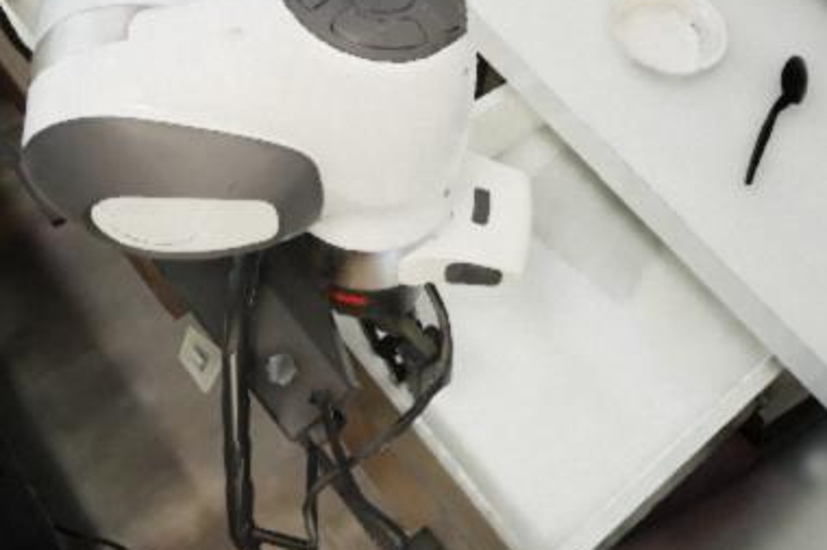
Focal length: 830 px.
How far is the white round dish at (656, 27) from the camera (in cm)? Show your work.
Actual size ≈ 8.4 cm
Edge pixels: (620, 43), (718, 10)
Size in the image = sqrt((718 - 620)^2 + (43 - 10)^2) = 103 px
Depth = focal length * actual size / size in the image = 830 * 8.4 / 103 = 67.7 cm
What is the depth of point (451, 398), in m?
0.656
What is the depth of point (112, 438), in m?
1.277
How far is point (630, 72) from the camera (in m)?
0.642
